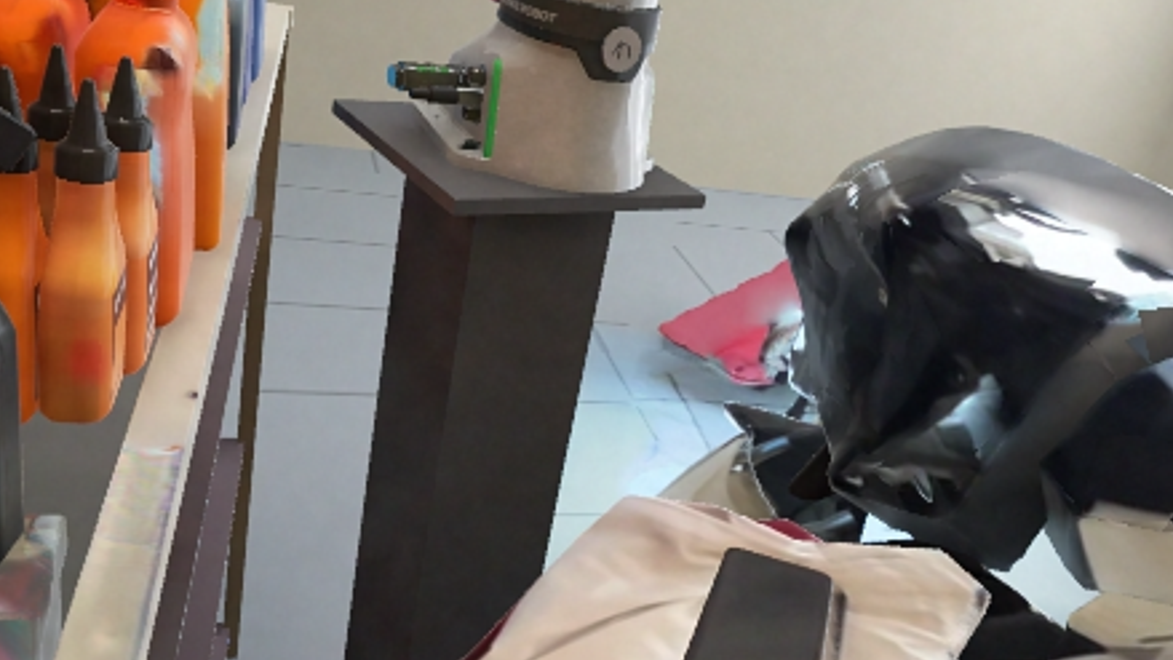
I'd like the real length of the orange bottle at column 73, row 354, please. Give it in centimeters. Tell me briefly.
Probably 15.8 centimeters.
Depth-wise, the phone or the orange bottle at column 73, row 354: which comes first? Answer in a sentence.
The orange bottle is closest.
